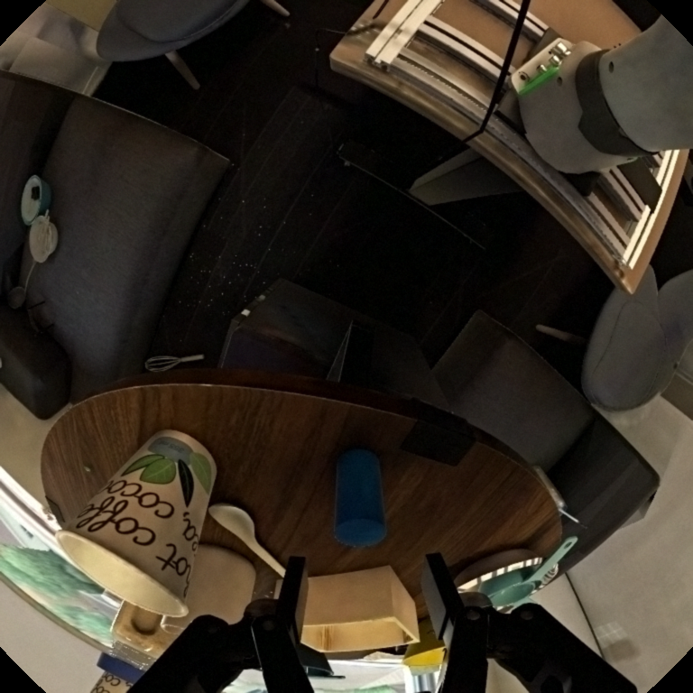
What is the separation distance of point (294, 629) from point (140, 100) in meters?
1.708

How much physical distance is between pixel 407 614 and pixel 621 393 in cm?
128.2

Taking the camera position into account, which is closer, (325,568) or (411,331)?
(325,568)

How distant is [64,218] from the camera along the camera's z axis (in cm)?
71.1

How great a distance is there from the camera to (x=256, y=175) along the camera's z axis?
1.066 m

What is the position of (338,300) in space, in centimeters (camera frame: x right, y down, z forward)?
(-3.1, -18.6, 125.6)

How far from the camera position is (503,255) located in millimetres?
1178

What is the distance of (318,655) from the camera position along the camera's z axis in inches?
13.87

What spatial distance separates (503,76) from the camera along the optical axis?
180 millimetres

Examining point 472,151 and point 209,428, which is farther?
point 472,151

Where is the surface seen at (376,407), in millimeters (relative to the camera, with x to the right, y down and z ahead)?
(19, 38, 196)

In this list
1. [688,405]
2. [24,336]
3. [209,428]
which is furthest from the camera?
[688,405]

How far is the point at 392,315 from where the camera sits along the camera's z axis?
1279 mm

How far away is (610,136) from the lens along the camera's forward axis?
0.177m

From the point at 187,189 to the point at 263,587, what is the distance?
0.970 metres

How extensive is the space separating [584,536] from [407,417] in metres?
1.337

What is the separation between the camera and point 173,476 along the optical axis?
16.5 cm
